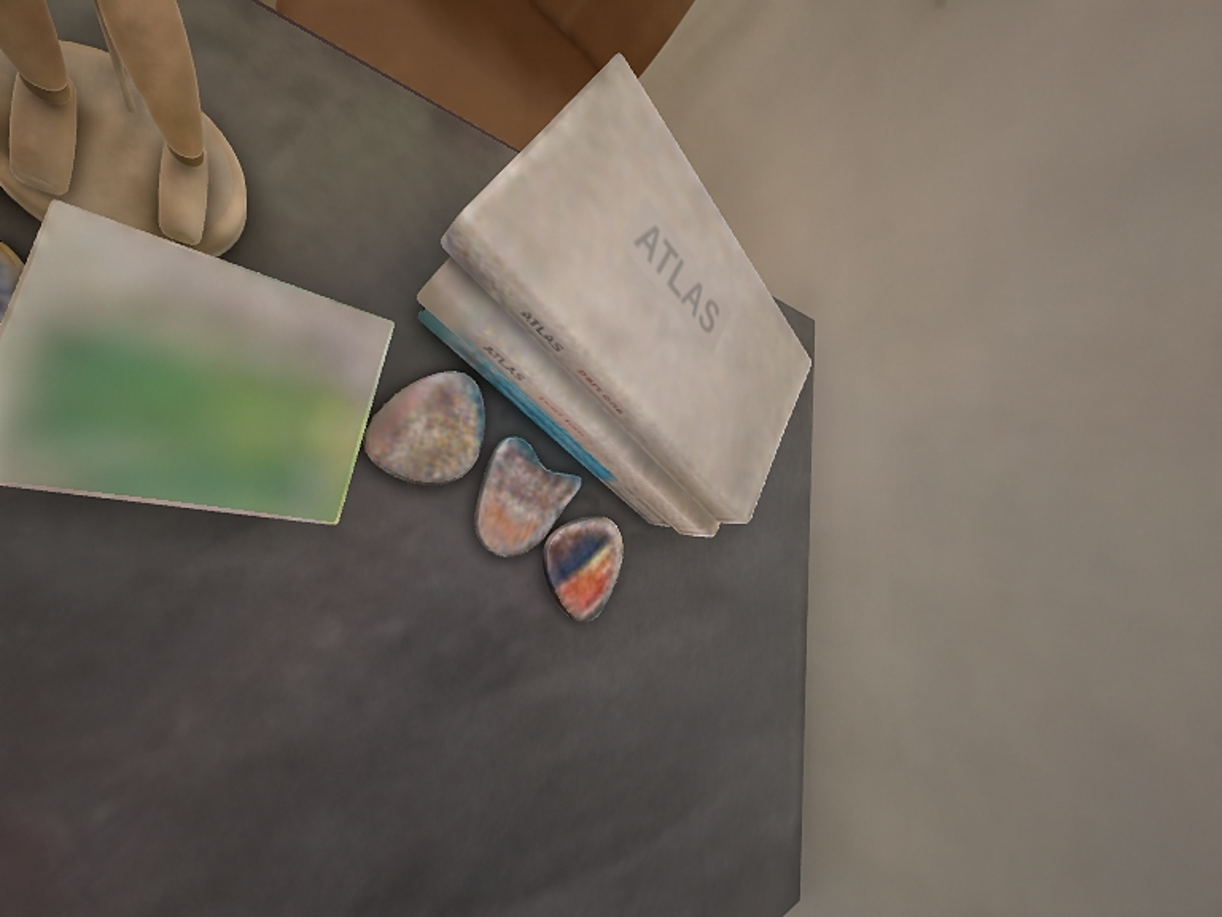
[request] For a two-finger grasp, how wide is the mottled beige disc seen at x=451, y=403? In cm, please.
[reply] 6.3 centimetres
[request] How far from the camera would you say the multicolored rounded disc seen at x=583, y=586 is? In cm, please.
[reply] 29.1 centimetres
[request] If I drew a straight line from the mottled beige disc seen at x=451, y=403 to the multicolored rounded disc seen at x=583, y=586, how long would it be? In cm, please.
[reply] 14.1 centimetres
